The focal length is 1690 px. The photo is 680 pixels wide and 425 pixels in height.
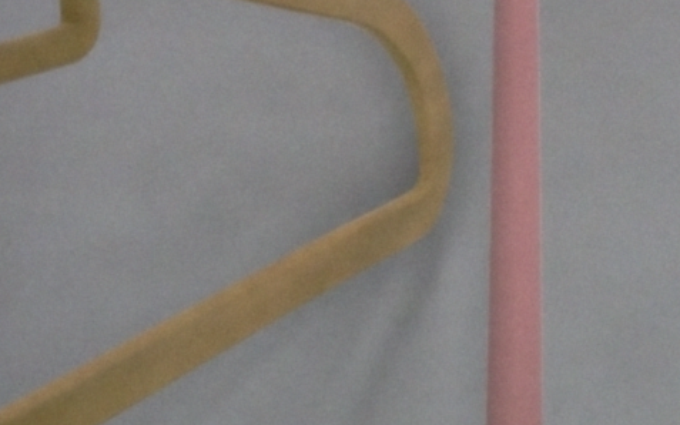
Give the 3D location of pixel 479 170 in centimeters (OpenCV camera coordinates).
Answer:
(3.7, -1.1, 44.5)

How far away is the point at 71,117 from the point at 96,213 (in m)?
0.026

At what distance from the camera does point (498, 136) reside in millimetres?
146

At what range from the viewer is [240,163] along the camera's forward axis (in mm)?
444

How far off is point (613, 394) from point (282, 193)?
10.8 cm

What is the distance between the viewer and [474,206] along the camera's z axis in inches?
17.63

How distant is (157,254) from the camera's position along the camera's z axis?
45.0cm

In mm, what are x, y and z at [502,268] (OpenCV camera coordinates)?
(13, 5, 134)

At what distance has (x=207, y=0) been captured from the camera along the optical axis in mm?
432

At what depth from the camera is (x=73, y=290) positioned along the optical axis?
453 mm

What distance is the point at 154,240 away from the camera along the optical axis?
0.449m

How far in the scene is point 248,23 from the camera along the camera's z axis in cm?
43.4

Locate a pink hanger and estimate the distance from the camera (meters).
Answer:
(523, 392), 0.125 meters
